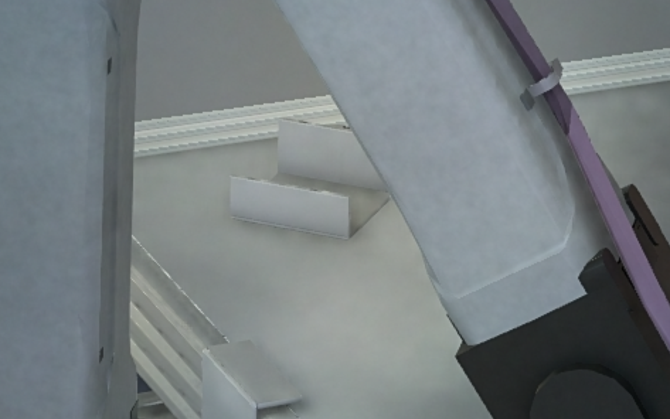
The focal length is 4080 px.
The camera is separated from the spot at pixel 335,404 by 1.75 metres.
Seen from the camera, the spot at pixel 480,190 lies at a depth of 1.26 metres.
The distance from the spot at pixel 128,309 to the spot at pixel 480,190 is 0.15 metres.
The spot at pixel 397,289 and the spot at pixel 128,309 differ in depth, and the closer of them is the spot at pixel 128,309.
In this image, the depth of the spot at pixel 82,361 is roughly 1.32 metres.
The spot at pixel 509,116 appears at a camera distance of 1.25 metres.
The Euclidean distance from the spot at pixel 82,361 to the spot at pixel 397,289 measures 0.55 metres.
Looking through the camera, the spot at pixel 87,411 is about 1.32 metres away.
